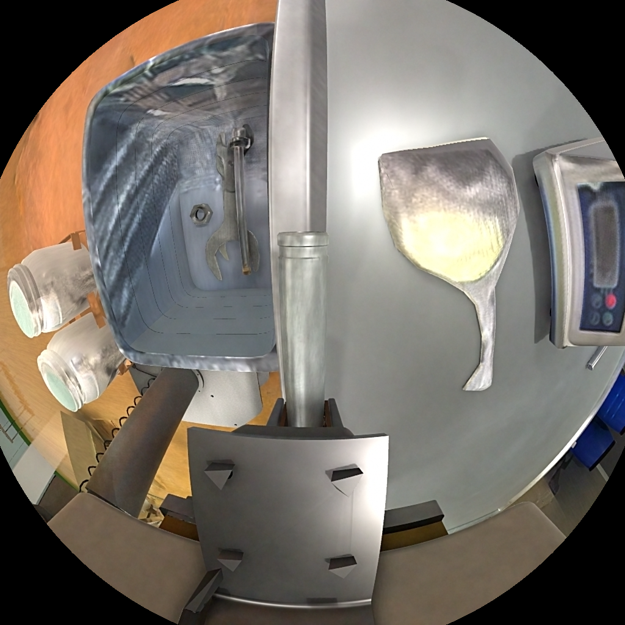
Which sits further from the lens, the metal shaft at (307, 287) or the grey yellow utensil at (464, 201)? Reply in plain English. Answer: Given the grey yellow utensil at (464, 201) and the metal shaft at (307, 287), the farther one from the lens is the grey yellow utensil.
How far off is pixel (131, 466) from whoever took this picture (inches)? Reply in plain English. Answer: The range from the camera to pixel (131, 466) is 14.4 inches.
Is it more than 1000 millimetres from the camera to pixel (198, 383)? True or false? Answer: False
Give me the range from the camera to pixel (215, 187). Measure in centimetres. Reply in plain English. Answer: From the viewpoint of this photo, pixel (215, 187) is 45.1 centimetres away.
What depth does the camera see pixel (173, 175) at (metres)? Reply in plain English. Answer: Relative to the camera, pixel (173, 175) sits at a depth of 0.412 metres.
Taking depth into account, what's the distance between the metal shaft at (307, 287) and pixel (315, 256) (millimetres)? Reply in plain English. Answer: Measured in 3D, the distance from the metal shaft at (307, 287) to pixel (315, 256) is 11 millimetres.
